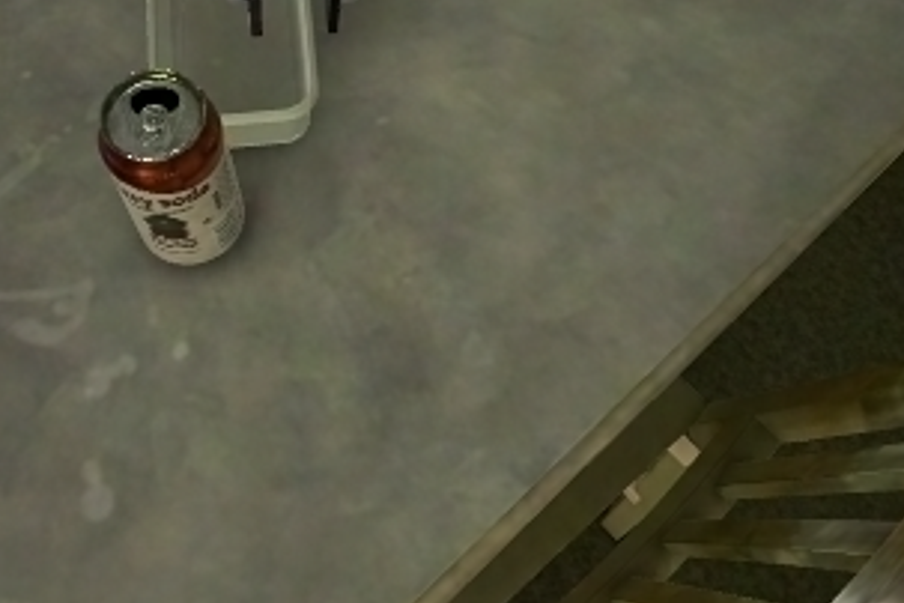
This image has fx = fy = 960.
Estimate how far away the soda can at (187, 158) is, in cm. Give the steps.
Actual size ≈ 6.3 cm
Edges: (119, 193), (226, 139)
Apparent size = sqrt((226 - 119)^2 + (193 - 139)^2) = 120 px
Depth = focal length * actual size / apparent size = 960 * 6.3 / 120 = 50.4 cm
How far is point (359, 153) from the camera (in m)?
0.62
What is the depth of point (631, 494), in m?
1.09
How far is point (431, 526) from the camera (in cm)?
53.1
